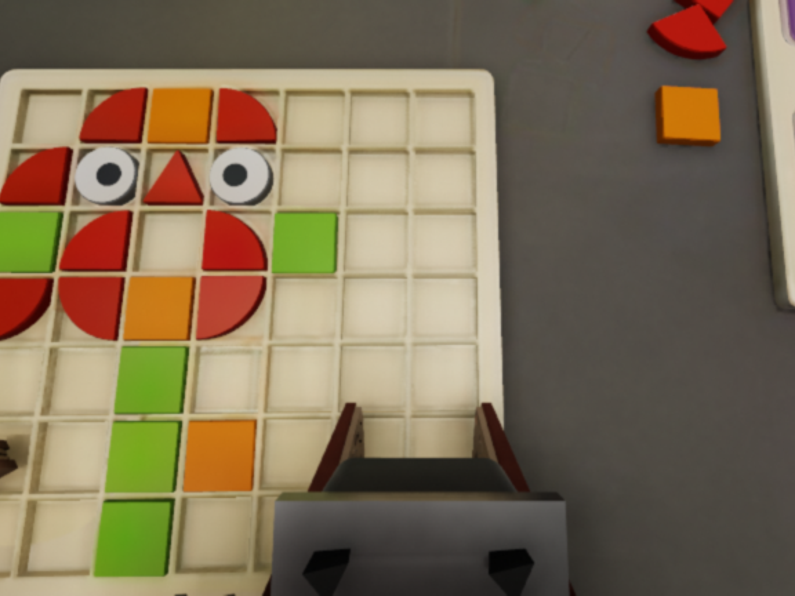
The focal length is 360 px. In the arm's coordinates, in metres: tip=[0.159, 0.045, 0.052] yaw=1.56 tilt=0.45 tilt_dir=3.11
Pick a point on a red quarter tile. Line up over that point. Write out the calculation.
Red quarter tile: pixel (24, 305)
Going straight down, the gripper lands at: (418, 421)
Error right in the picture ≈ -0.159 m
Error up in the picture ≈ 0.046 m
Picture right, in the arm's axes = (cos(yaw), sin(yaw)) = (cos(1.56), sin(1.56)) = (0.011, 1.000)
Picture up, in the arm's axes = (-sin(yaw), cos(yaw)) = (-1.000, 0.011)
Move = error right × picture right + error up × picture up = -0.159 × (0.011, 1.000) + 0.046 × (-1.000, 0.011) = (-0.048, -0.158) m
New position = tip + move = (0.159, 0.045) + (-0.048, -0.158) = (0.111, -0.113) m
Distance to move = √((-0.048)² + (-0.158)²) = 0.165 m
Lined up already (within 0.02 m)? 0.165 ≥ 0.02, so no
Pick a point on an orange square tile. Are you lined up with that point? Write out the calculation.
Orange square tile: pixel (681, 122)
Going straight down, the gripper lands at: (418, 421)
Error right in the picture ≈ 0.119 m
Error up in the picture ≈ 0.130 m
Picture right, in the arm's axes = (cos(yaw), sin(yaw)) = (cos(1.56), sin(1.56)) = (0.011, 1.000)
Picture up, in the arm's axes = (-sin(yaw), cos(yaw)) = (-1.000, 0.011)
Move = error right × picture right + error up × picture up = 0.119 × (0.011, 1.000) + 0.130 × (-1.000, 0.011) = (-0.129, 0.120) m
New position = tip + move = (0.159, 0.045) + (-0.129, 0.120) = (0.030, 0.165) m
Distance to move = √((-0.129)² + 0.120²) = 0.176 m
Lined up (within 0.02 m)? 0.176 ≥ 0.02, so no
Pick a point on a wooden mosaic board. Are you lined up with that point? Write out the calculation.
Wooden mosaic board: pixel (429, 236)
Going straight down, the gripper lands at: (418, 421)
Error right in the picture ≈ 0.005 m
Error up in the picture ≈ 0.077 m
Picture right, in the arm's axes = (cos(yaw), sin(yaw)) = (cos(1.56), sin(1.56)) = (0.011, 1.000)
Picture up, in the arm's axes = (-sin(yaw), cos(yaw)) = (-1.000, 0.011)
Move = error right × picture right + error up × picture up = 0.005 × (0.011, 1.000) + 0.077 × (-1.000, 0.011) = (-0.077, 0.006) m
New position = tip + move = (0.159, 0.045) + (-0.077, 0.006) = (0.082, 0.051) m
Distance to move = √((-0.077)² + 0.006²) = 0.077 m
Lined up (within 0.02 m)? 0.077 ≥ 0.02, so no
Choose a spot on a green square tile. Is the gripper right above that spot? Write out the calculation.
Green square tile: pixel (130, 451)
Going straight down, the gripper lands at: (418, 421)
Error right in the picture ≈ -0.110 m
Error up in the picture ≈ -0.010 m
Picture right, in the arm's axes = (cos(yaw), sin(yaw)) = (cos(1.56), sin(1.56)) = (0.011, 1.000)
Picture up, in the arm's axes = (-sin(yaw), cos(yaw)) = (-1.000, 0.011)
Move = error right × picture right + error up × picture up = -0.110 × (0.011, 1.000) + (-0.010) × (-1.000, 0.011) = (0.009, -0.110) m
New position = tip + move = (0.159, 0.045) + (0.009, -0.110) = (0.168, -0.065) m
Distance to move = √(0.009² + (-0.110)²) = 0.110 m
Lined up (within 0.02 m)? 0.110 ≥ 0.02, so no
